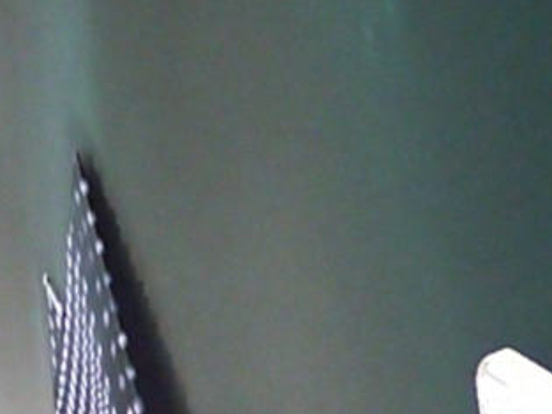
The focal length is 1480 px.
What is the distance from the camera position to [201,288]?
0.456 metres

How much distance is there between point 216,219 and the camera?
0.426 metres

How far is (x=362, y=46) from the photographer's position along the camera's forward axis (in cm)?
30.6

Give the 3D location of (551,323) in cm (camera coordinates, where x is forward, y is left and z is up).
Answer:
(26.7, -4.8, -2.1)

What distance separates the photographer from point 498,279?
0.280 meters

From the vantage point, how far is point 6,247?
29.91 inches

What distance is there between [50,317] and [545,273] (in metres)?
0.452

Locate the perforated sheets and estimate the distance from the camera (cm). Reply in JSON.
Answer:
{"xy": [110, 397], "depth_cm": 54.8}

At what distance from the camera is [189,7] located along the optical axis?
398 mm

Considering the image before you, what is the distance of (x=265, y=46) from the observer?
0.355 m

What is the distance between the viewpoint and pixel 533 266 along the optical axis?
0.267 metres

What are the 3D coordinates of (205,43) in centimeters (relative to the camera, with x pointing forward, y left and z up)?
(39.4, 1.9, 4.4)

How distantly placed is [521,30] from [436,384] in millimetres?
96
